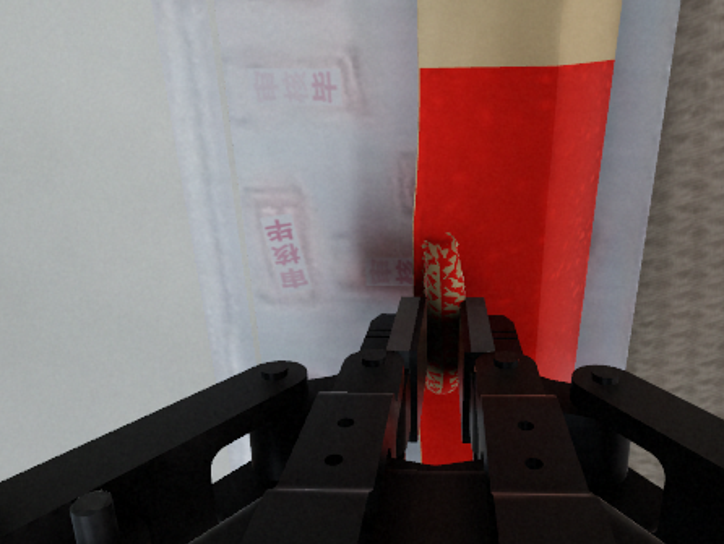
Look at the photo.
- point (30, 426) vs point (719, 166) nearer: point (719, 166)
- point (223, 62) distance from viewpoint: 18.1 cm
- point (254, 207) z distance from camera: 19.8 cm
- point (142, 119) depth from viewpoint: 19.2 cm
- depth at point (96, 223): 20.9 cm
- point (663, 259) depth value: 19.2 cm
